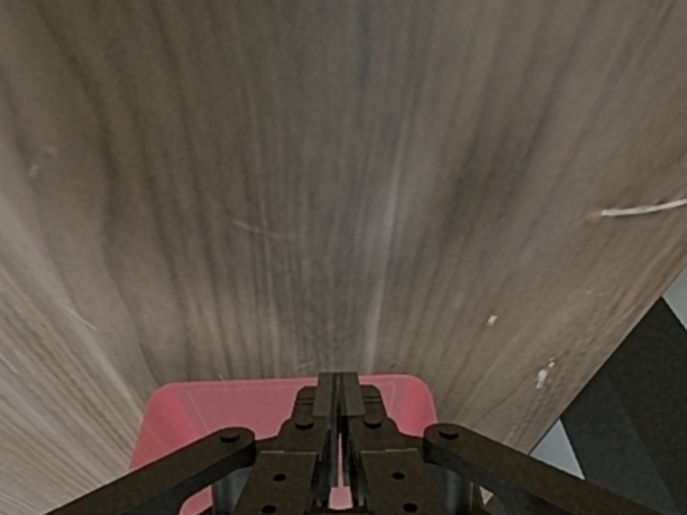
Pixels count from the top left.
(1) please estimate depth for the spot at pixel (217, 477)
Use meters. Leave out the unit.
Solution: 0.090
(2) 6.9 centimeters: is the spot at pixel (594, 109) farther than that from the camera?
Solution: yes
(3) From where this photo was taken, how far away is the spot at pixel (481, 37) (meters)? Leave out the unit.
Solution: 0.098
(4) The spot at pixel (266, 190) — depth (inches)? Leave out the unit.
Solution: 4.7
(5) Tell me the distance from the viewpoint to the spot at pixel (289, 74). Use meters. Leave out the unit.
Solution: 0.100
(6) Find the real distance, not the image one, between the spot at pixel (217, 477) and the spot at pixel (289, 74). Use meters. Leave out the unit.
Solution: 0.090
